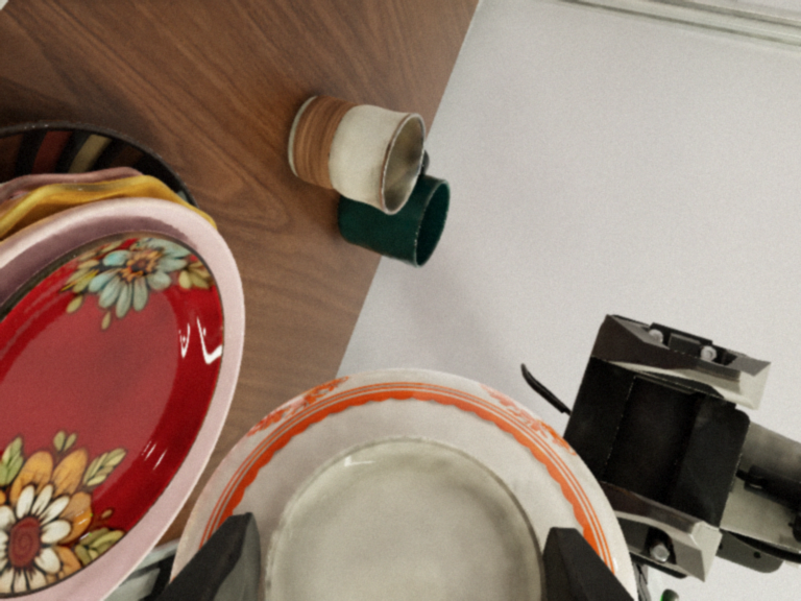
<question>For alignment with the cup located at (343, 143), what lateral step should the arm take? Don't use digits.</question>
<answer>Left forty-nine millimetres.</answer>
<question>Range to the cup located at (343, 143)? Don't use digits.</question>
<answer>Four hundred twenty-seven millimetres.</answer>
